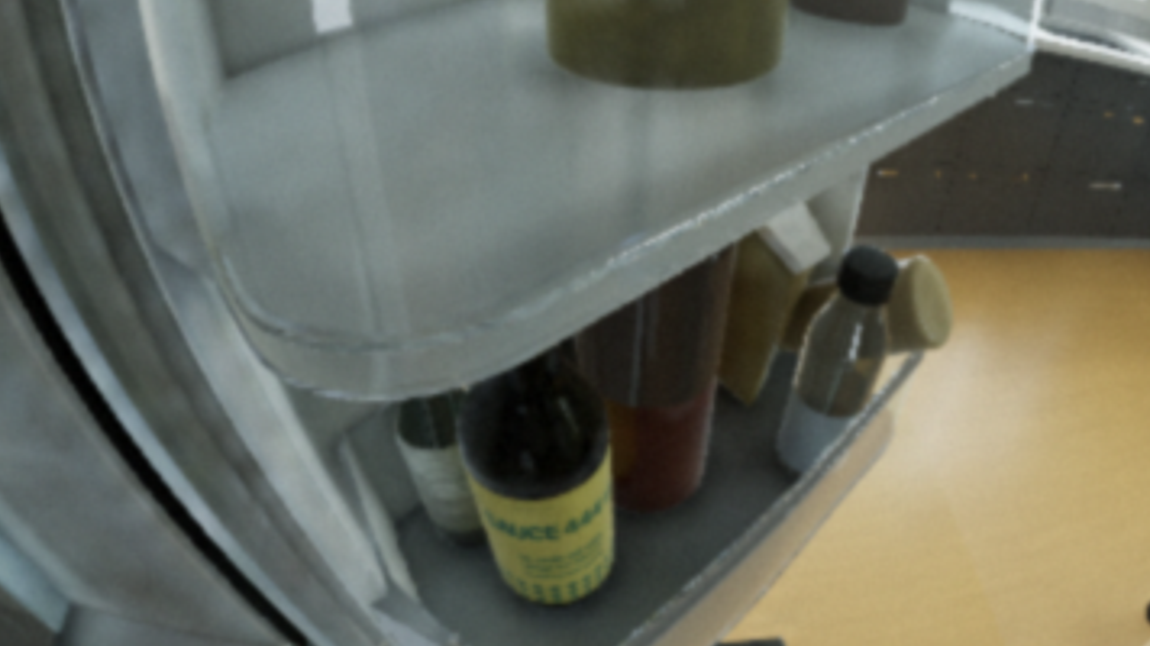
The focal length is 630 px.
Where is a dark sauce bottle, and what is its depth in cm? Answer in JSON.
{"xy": [518, 444], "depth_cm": 22.9}
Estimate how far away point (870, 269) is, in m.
0.294
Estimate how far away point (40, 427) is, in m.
0.178
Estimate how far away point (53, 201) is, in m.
0.118
